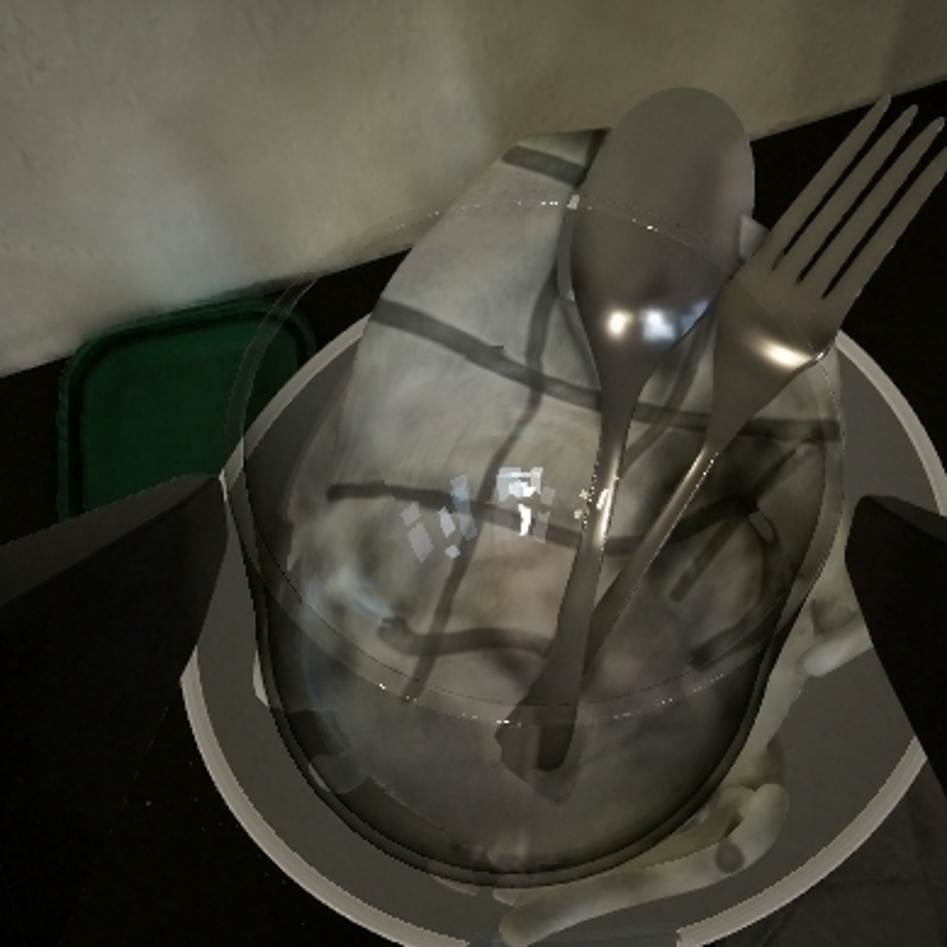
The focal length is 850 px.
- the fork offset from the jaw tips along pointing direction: 2.0 inches
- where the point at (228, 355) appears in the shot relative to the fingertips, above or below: above
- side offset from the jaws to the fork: right 2.1 inches
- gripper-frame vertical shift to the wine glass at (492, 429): down 0.6 inches
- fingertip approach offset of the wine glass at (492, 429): 2.7 inches
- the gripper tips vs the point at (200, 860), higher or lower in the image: higher
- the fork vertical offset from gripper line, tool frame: up 0.5 inches
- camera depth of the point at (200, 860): 9.5 inches
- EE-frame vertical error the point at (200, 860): down 5.8 inches
